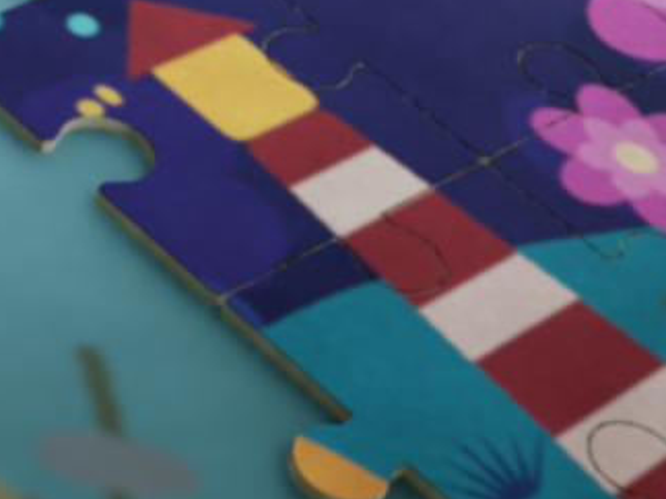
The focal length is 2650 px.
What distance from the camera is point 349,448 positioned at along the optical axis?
260 millimetres

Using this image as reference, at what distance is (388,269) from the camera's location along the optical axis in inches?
11.12

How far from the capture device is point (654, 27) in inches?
13.07

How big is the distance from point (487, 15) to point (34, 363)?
0.291 ft

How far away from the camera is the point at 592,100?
316mm

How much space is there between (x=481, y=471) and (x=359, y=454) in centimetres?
1.3

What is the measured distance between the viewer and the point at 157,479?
0.253m

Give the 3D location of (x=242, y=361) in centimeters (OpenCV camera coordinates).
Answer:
(-0.9, 1.1, 26.9)

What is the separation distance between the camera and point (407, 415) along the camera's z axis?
266mm

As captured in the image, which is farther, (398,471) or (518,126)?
(518,126)

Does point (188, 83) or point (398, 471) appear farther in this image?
point (188, 83)

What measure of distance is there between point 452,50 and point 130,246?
57 millimetres

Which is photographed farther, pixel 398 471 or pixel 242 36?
pixel 242 36

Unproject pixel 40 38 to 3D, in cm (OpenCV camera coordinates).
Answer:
(-3.2, -2.3, 29.4)

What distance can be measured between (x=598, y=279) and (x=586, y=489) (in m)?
0.033

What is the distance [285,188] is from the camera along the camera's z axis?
28.7 cm

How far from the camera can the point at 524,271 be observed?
0.289 metres

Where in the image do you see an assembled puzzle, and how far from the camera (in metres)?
(192, 5), 0.307 metres
